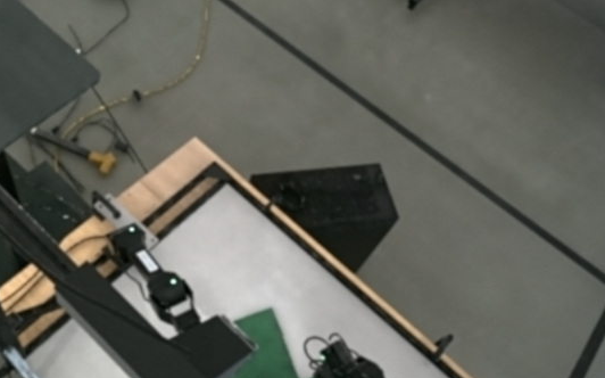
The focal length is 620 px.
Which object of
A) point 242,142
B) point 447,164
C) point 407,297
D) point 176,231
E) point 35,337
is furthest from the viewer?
point 447,164

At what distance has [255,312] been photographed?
1.625 m

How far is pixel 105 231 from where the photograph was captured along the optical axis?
1.639m

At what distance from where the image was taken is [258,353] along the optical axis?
5.140ft

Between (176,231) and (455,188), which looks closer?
(176,231)

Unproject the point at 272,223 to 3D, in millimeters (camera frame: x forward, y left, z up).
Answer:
(1770, 87, -99)

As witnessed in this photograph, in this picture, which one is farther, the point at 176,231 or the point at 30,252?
the point at 176,231

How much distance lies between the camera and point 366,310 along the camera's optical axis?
1705 millimetres

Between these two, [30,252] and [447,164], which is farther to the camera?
[447,164]

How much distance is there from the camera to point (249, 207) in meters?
1.779

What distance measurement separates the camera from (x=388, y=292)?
2617mm

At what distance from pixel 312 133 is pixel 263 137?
0.241 metres

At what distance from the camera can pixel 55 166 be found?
8.327ft

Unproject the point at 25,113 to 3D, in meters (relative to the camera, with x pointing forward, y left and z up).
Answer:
(1.554, 0.721, 0.197)

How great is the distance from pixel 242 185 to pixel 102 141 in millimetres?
1110

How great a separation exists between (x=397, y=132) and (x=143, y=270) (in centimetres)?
195.5

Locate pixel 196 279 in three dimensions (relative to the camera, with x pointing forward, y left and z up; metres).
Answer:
(1.631, 0.283, -0.240)

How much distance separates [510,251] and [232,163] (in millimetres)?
1303

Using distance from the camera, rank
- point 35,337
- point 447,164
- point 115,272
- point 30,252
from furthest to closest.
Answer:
1. point 447,164
2. point 115,272
3. point 35,337
4. point 30,252

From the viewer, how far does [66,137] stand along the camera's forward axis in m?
2.622

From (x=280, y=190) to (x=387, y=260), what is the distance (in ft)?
2.529

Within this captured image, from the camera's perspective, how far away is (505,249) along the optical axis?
286.4cm

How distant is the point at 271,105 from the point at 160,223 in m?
1.398
